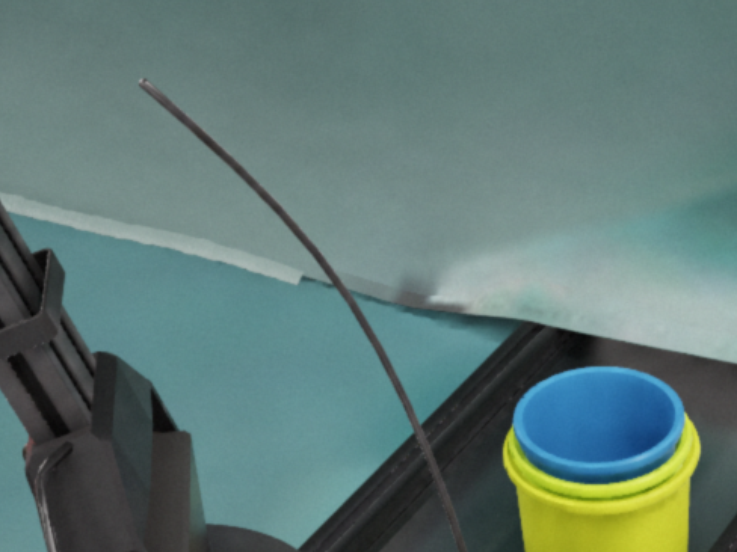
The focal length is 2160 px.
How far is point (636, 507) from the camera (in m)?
0.90
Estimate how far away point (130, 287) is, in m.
1.18
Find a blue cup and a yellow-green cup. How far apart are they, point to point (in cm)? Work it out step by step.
Blue cup: at (589, 448), depth ≈ 96.6 cm
Yellow-green cup: at (635, 533), depth ≈ 90.9 cm
Gap across the image ≈ 3.5 cm
Depth gap = 96.6 − 90.9 = 5.7 cm
Total distance = √(gap across the image² + depth gap²) = √(3.5² + 5.7²) = 6.7 cm
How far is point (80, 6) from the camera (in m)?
1.24
